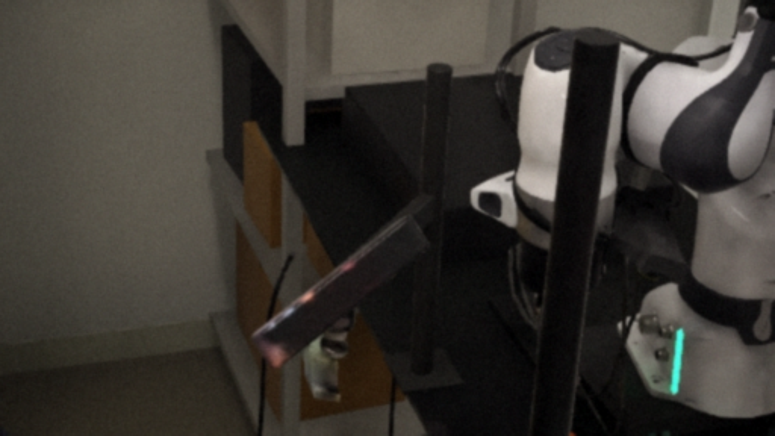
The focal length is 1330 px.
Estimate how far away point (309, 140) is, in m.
2.205
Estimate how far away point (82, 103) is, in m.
2.804
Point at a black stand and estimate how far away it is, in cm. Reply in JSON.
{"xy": [575, 194], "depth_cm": 80.1}
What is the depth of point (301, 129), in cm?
217.5
